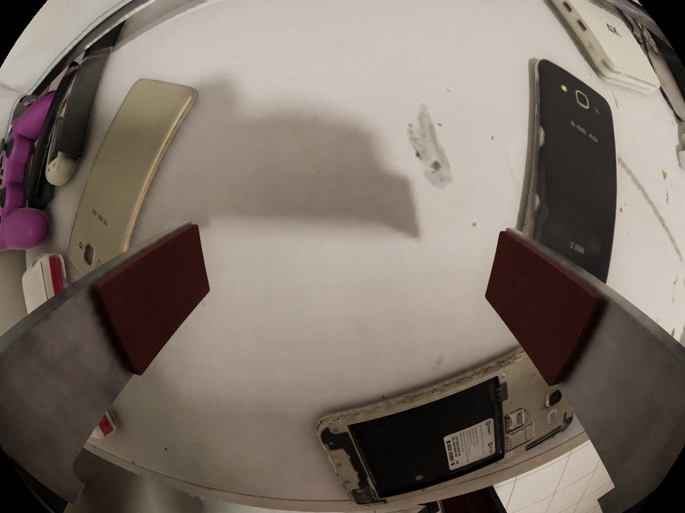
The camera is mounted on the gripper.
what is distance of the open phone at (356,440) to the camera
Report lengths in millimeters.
118mm
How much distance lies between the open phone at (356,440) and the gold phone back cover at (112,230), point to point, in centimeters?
19.2cm
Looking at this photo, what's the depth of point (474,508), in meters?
0.366m
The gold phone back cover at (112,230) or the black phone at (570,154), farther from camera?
the gold phone back cover
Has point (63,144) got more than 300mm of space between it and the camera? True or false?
false
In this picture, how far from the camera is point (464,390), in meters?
0.115m
